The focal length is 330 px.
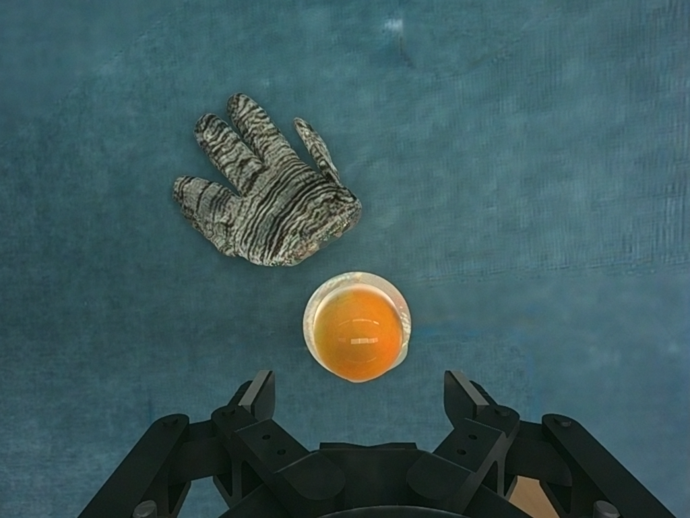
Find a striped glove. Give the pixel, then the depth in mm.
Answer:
(282, 203), 252 mm

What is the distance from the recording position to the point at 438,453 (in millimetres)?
92

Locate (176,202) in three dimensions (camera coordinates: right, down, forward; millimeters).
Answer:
(-137, -46, 272)

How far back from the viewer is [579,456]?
98 millimetres

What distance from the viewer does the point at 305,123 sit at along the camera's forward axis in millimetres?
255

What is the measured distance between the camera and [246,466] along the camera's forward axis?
0.101 m

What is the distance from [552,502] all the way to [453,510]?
62 millimetres

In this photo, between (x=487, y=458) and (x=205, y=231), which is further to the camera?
(x=205, y=231)

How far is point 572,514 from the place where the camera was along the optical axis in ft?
0.322

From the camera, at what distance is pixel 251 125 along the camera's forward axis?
263 millimetres

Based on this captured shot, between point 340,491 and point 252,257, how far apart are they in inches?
8.02

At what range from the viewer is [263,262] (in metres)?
0.256

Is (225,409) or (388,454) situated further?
(225,409)

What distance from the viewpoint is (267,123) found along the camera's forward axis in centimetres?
26.4

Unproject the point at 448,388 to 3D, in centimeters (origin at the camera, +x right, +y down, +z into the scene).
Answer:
(5.0, 6.3, 16.1)

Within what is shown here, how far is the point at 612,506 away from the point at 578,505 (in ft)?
0.061

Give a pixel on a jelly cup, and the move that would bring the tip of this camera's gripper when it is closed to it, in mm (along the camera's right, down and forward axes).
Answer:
(354, 320), offset (-1, -23, 55)
